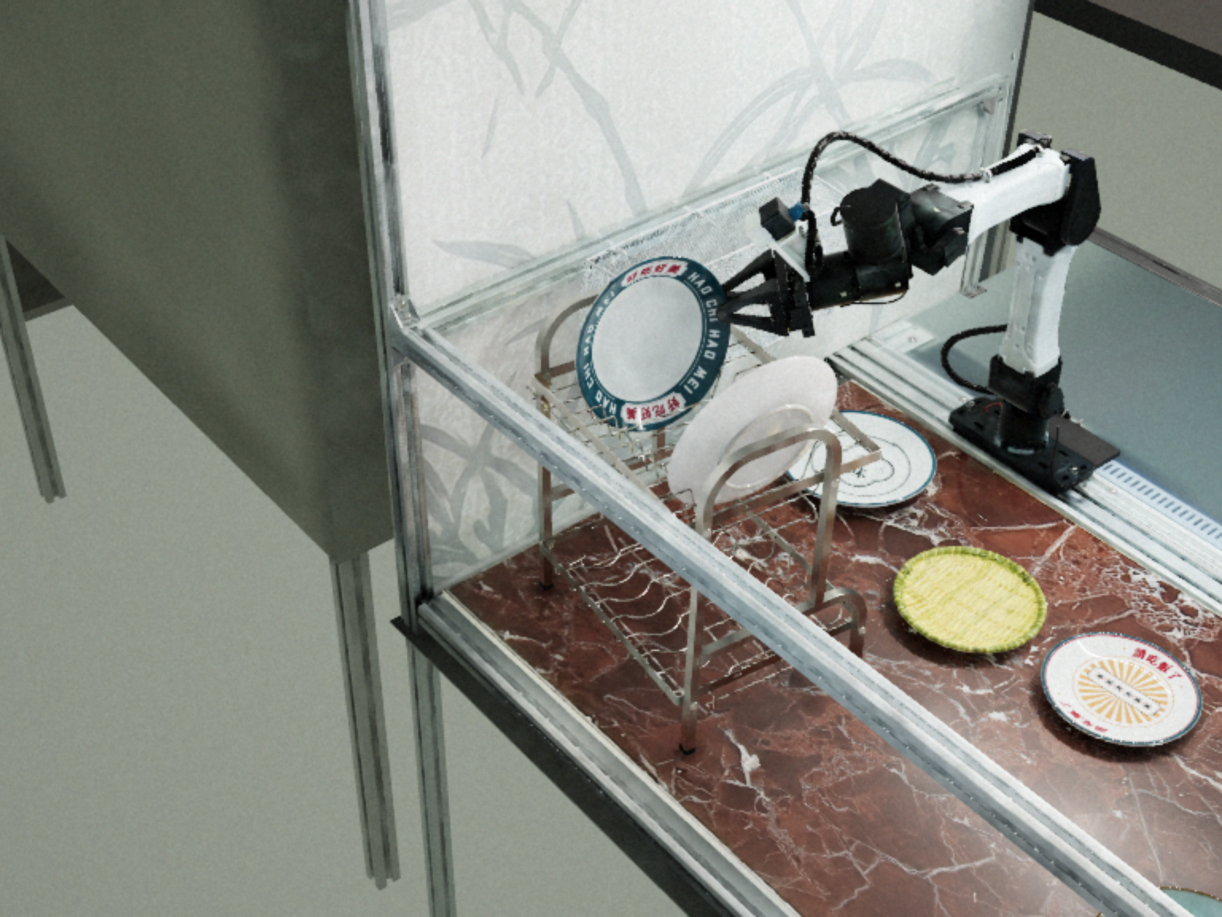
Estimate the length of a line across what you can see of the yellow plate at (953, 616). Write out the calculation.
Real size ≈ 18.1 cm
Edges: (894, 580), (1045, 618)
Size in pixels = √((1045 − 894)² + (618 − 580)²) = 156 px
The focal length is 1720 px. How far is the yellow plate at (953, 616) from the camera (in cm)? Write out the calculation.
Depth = focal length × real size ÷ size in pixels = 1720 × 18.1 ÷ 156 = 199.6 cm
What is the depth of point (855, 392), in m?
2.418
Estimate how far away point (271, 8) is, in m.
1.758
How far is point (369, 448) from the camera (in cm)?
215.9
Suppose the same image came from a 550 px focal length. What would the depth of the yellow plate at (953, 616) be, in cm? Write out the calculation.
Depth = focal length × real size ÷ size in pixels = 550 × 18.1 ÷ 156 = 63.8 cm
